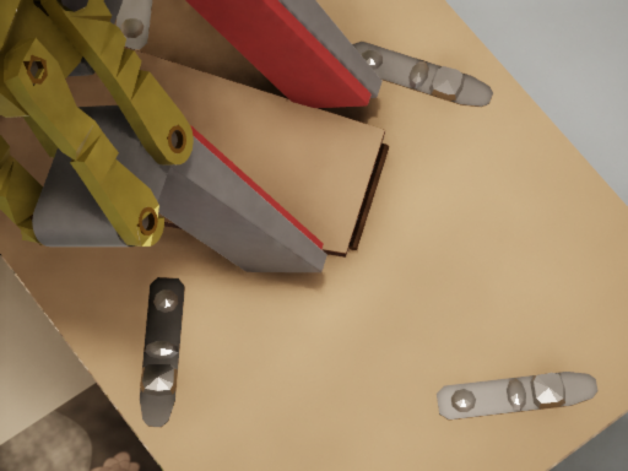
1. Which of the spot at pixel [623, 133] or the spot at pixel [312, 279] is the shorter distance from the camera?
The spot at pixel [312, 279]
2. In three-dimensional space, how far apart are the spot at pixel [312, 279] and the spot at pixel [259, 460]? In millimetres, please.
47 mm
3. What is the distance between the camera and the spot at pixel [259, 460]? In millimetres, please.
533 mm
